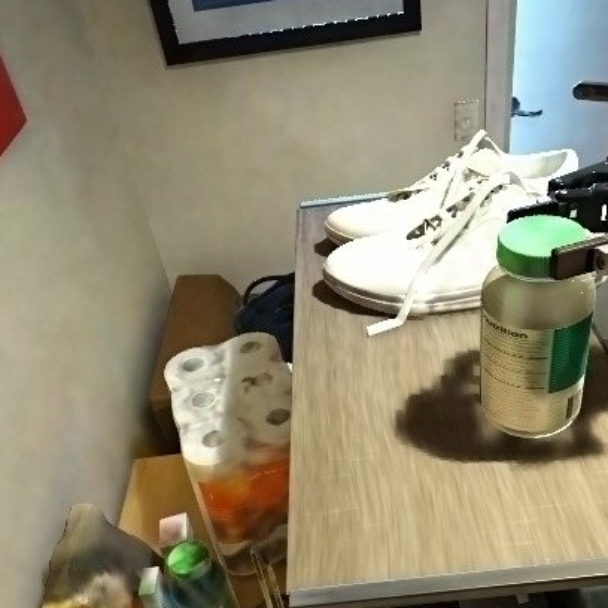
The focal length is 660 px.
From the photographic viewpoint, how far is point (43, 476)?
3.634 feet

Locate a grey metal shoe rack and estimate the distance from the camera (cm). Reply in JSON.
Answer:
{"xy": [531, 523], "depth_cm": 45.8}

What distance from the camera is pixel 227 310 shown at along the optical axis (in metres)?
1.863

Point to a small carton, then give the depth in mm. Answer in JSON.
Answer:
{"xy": [157, 604], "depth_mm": 987}

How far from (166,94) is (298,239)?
1.091 m

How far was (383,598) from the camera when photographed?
429 mm

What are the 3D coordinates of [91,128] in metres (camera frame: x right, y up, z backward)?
(-0.486, 0.399, -1.630)

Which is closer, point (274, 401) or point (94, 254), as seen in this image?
point (274, 401)

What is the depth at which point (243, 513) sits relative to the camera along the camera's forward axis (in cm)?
108.3

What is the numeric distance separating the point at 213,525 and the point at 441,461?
0.678 m

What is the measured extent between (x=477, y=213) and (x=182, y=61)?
1.287 m

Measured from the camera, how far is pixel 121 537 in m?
1.115

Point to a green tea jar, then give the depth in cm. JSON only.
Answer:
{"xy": [198, 583], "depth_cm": 99.3}

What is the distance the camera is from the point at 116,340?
156.1cm

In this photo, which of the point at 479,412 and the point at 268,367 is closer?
the point at 479,412

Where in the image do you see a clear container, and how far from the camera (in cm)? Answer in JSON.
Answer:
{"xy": [556, 324], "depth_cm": 43.6}

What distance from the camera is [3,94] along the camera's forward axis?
1.195 m

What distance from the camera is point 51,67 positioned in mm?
1447

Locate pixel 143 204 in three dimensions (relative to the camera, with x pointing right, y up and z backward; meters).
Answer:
(-0.450, 0.275, -1.966)

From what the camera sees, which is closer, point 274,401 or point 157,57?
point 274,401

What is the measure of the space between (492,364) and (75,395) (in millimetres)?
993
